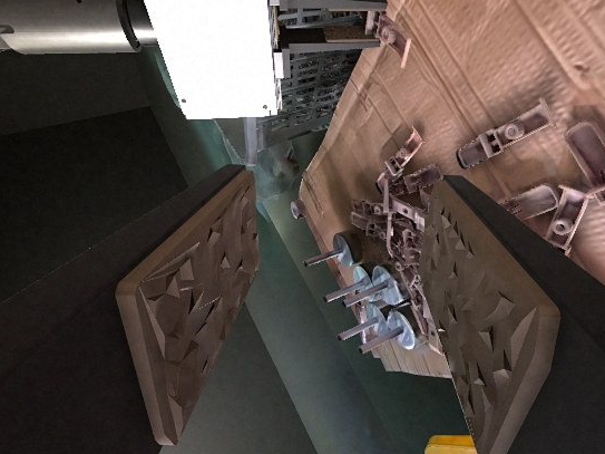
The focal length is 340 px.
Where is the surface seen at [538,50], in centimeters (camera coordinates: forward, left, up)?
(21.5, -16.0, 11.8)

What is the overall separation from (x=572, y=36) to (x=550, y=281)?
0.812ft

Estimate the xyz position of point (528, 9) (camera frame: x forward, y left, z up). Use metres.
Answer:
(0.212, -0.150, 0.143)

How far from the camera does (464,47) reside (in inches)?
10.51

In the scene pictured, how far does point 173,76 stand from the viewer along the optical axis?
0.286 metres

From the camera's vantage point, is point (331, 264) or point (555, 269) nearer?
point (555, 269)

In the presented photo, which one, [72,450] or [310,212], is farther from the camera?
[310,212]

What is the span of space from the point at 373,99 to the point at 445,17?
0.437 ft

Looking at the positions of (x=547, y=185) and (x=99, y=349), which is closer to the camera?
(x=99, y=349)

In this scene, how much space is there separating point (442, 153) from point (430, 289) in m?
0.300

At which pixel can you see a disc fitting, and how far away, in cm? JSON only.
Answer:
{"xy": [409, 337], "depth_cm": 44.5}

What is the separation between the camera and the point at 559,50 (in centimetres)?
20.4

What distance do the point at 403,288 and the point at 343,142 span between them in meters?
0.228

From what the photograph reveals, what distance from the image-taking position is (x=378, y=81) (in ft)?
1.253

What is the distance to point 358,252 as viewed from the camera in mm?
539

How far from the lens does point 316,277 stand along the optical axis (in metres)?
1.827

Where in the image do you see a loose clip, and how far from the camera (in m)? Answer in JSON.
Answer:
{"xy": [595, 157], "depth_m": 0.203}

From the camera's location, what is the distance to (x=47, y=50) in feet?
0.886

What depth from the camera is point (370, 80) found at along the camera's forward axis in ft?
1.289
